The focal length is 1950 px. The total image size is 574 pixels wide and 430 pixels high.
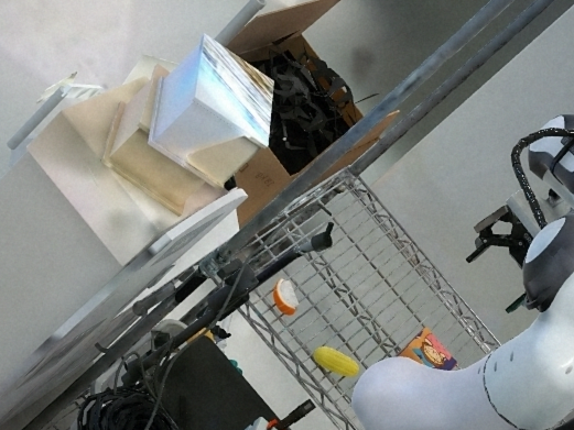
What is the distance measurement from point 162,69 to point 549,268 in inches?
36.79

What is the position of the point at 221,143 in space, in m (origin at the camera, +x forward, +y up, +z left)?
(2.766, 0.101, 0.092)

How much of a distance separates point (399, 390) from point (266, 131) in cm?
57.3

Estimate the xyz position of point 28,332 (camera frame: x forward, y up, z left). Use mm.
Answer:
(3032, -182, 399)

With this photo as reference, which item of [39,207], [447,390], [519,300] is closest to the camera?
[447,390]

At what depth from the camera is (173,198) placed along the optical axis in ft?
9.462

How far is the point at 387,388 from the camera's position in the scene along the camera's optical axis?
2.350 metres

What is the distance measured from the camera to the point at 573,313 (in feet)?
7.107

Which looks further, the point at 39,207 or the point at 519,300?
the point at 39,207

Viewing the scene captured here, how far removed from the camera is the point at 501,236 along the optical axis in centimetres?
275.7

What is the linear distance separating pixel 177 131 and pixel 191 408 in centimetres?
39.3

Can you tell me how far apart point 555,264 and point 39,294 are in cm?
108.6

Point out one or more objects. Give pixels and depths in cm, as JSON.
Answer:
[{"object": "yellow toy corn", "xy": [324, 354], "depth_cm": 308.8}, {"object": "box", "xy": [195, 116], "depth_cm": 273.7}]

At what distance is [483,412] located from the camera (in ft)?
7.314

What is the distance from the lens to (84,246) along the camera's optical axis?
9.638ft

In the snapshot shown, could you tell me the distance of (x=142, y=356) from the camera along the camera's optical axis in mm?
3633

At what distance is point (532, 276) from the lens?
217.3 centimetres

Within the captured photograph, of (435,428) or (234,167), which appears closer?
(435,428)
